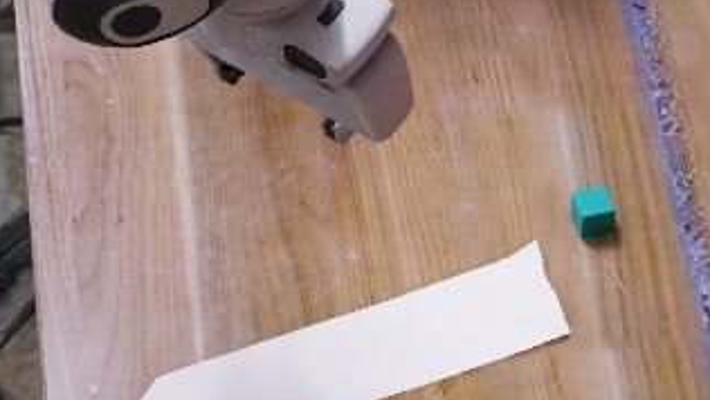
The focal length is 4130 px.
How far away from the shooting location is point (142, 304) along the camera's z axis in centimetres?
293.7

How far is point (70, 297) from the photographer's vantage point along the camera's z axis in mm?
2940

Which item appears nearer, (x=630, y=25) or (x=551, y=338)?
(x=551, y=338)

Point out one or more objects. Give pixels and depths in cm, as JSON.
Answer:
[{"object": "teal block", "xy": [601, 216], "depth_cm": 297.2}, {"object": "white paper strip", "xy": [502, 317], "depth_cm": 293.1}]

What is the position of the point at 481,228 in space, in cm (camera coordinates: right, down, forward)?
(9.2, 2.0, 299.2)

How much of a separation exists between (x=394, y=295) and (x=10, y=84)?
1.396 metres

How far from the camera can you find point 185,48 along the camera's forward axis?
3.107 meters

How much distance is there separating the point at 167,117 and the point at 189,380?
25.4 centimetres

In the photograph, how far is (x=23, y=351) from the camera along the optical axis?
403.6cm

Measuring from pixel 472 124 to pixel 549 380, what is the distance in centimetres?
24.9

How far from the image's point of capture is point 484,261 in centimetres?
297.0

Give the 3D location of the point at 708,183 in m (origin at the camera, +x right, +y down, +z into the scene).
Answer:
(0.259, -0.012, 3.025)

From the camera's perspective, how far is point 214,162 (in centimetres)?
303.0

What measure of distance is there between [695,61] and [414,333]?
346 millimetres

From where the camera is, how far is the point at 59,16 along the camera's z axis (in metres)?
2.535

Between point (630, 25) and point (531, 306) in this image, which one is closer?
point (531, 306)

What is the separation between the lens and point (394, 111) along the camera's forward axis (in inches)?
104.42
